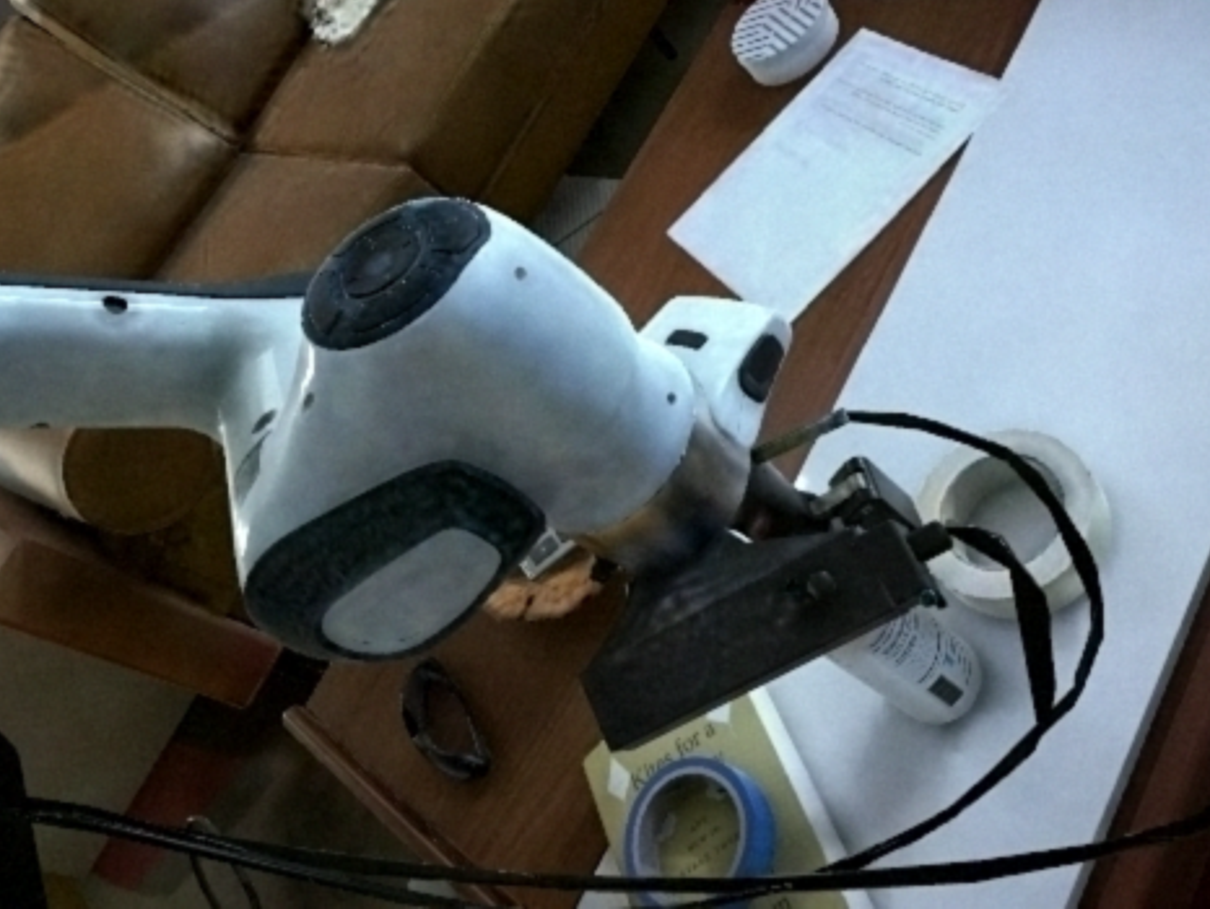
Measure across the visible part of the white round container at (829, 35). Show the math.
Real span ≈ 9.3 cm
Edge pixels: (763, 83), (838, 23)
Span in pixels = √((838 − 763)² + (83 − 23)²) = 96 px
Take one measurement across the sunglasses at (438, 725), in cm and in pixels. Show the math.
Real span ≈ 5.2 cm
Edge pixels: (412, 738), (472, 709)
Span in pixels = √((472 − 412)² + (738 − 709)²) = 67 px
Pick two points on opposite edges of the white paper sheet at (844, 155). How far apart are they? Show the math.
Real span ≈ 28.1 cm
Edge pixels: (723, 282), (939, 57)
Span in pixels = √((939 − 723)² + (282 − 57)²) = 312 px
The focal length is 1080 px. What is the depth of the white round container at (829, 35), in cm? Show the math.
Distance from the camera = focal length × real span ÷ span in pixels = 1080 × 9.3 ÷ 96 = 104.6 cm
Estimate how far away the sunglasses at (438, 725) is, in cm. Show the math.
Distance from the camera = focal length × real span ÷ span in pixels = 1080 × 5.2 ÷ 67 = 83.8 cm
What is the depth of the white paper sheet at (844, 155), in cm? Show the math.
Distance from the camera = focal length × real span ÷ span in pixels = 1080 × 28.1 ÷ 312 = 97.3 cm
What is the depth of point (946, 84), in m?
0.949
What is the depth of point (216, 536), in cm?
139.8
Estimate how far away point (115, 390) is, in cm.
43.0
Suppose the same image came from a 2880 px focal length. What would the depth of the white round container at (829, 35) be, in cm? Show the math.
Distance from the camera = focal length × real span ÷ span in pixels = 2880 × 9.3 ÷ 96 = 279.0 cm
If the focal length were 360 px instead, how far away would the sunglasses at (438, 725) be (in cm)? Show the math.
Distance from the camera = focal length × real span ÷ span in pixels = 360 × 5.2 ÷ 67 = 27.9 cm
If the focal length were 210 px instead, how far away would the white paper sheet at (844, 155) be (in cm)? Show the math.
Distance from the camera = focal length × real span ÷ span in pixels = 210 × 28.1 ÷ 312 = 18.9 cm
